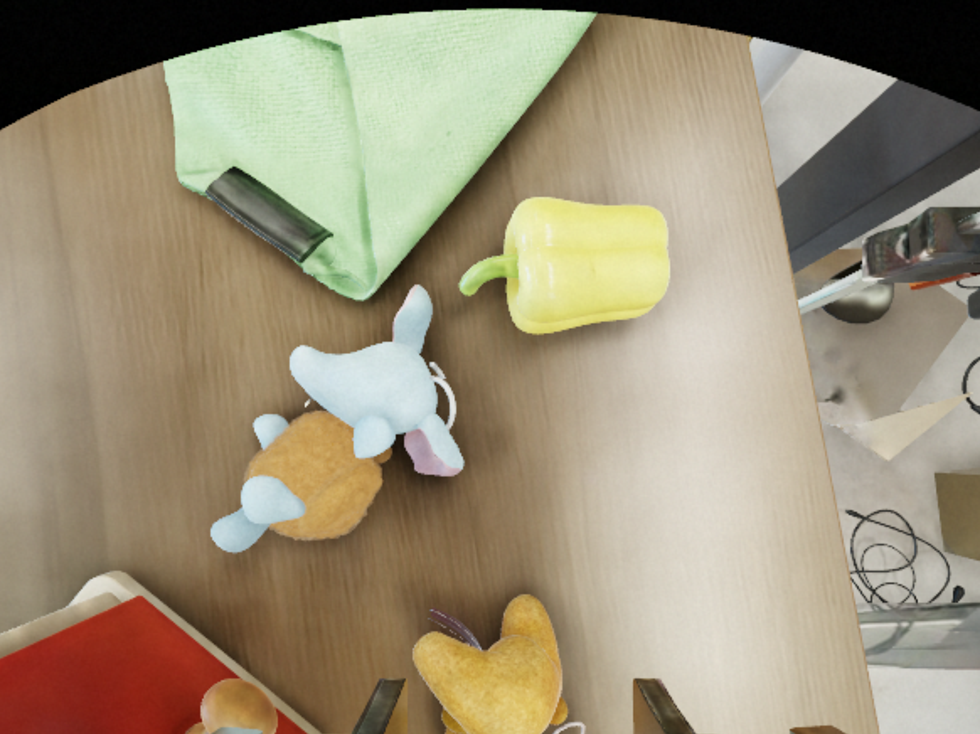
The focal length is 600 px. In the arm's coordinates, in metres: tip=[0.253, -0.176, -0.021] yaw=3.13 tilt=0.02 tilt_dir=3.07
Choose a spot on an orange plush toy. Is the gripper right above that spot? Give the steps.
Orange plush toy: pixel (494, 686)
Spot straight below the gripper: (513, 670)
Offset right in the picture ≈ -0.006 m
Offset up in the picture ≈ -0.003 m
Picture right, in the arm's axes = (cos(yaw), sin(yaw)) = (cos(3.13), sin(3.13)) = (-1.000, 0.012)
Picture up, in the arm's axes = (-sin(yaw), cos(yaw)) = (-0.012, -1.000)
Move = offset right × picture right + offset up × picture up = -0.006 × (-1.000, 0.012) + (-0.003) × (-0.012, -1.000) = (0.006, 0.003) m
New position = tip + move = (0.253, -0.176) + (0.006, 0.003) = (0.259, -0.173) m
Length of the move = √(0.006² + 0.003²) = 0.007 m
Lined up (within 0.02 m)? 0.007 < 0.02, so yes
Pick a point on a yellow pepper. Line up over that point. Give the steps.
Yellow pepper: pixel (613, 276)
Spot straight below the gripper: (513, 670)
Offset right in the picture ≈ 0.035 m
Offset up in the picture ≈ 0.128 m
Picture right, in the arm's axes = (cos(yaw), sin(yaw)) = (cos(3.13), sin(3.13)) = (-1.000, 0.012)
Picture up, in the arm's axes = (-sin(yaw), cos(yaw)) = (-0.012, -1.000)
Move = offset right × picture right + offset up × picture up = 0.035 × (-1.000, 0.012) + 0.128 × (-0.012, -1.000) = (-0.037, -0.128) m
New position = tip + move = (0.253, -0.176) + (-0.037, -0.128) = (0.216, -0.304) m
Length of the move = √((-0.037)² + (-0.128)²) = 0.133 m
Lined up to begin with (within 0.02 m)? 0.133 ≥ 0.02, so no
